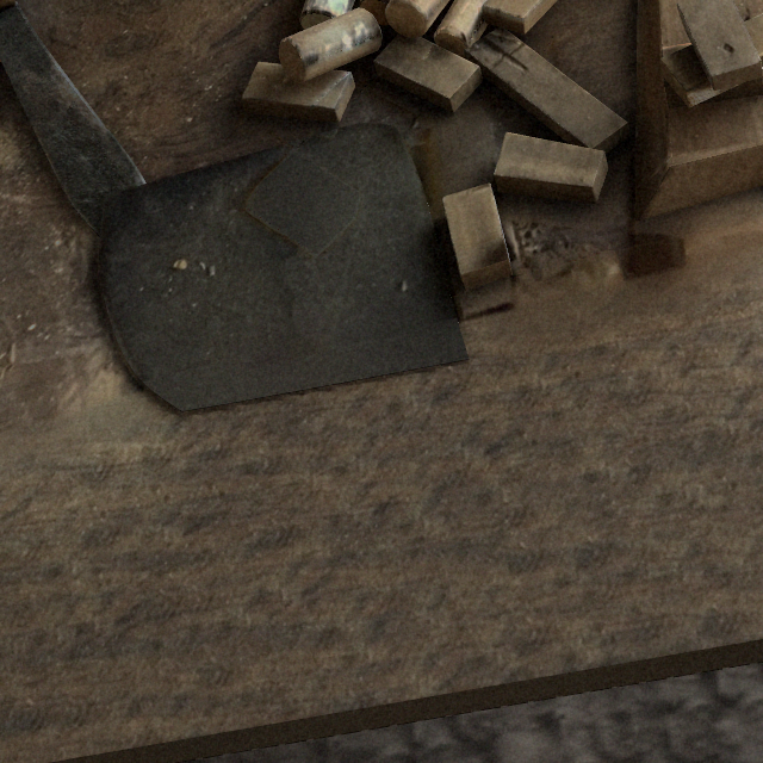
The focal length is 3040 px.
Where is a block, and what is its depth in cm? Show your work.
Position in the image: (404, 54)
Endpoints: (384, 48), (472, 92)
Size in the image = √((472 − 384)² + (92 − 48)²) = 98 px
Real size ≈ 4.8 cm
Distance = focal length × real size ÷ size in the image = 3040 × 4.8 ÷ 98 = 148.9 cm
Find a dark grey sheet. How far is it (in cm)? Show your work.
Position in the image: (227, 296)
Endpoints: (109, 321), (434, 235)
Size in the image = √((434 − 109)² + (321 − 235)²) = 336 px
Real size ≈ 15.2 cm
Distance = focal length × real size ÷ size in the image = 3040 × 15.2 ÷ 336 = 137.5 cm
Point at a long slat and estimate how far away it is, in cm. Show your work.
Position in the image: (549, 85)
Endpoints: (531, 113), (562, 72)
Size in the image = √((562 − 531)² + (113 − 72)²) = 51 px
Real size ≈ 2.3 cm
Distance = focal length × real size ÷ size in the image = 3040 × 2.3 ÷ 51 = 137.1 cm
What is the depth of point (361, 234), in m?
1.376
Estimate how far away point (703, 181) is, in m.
1.344
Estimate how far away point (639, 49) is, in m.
1.401
